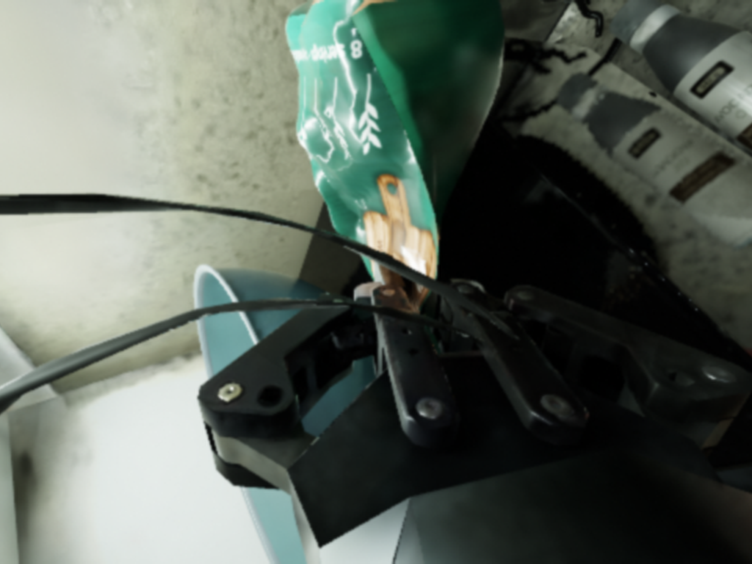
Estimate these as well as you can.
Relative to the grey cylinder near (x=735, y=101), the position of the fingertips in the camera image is lower.
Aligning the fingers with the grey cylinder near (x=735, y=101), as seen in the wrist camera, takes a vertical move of 7.0 centimetres up.
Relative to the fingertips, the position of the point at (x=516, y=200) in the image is higher.
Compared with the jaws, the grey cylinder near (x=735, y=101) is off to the right.
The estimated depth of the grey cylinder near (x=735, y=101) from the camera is 26.7 centimetres.
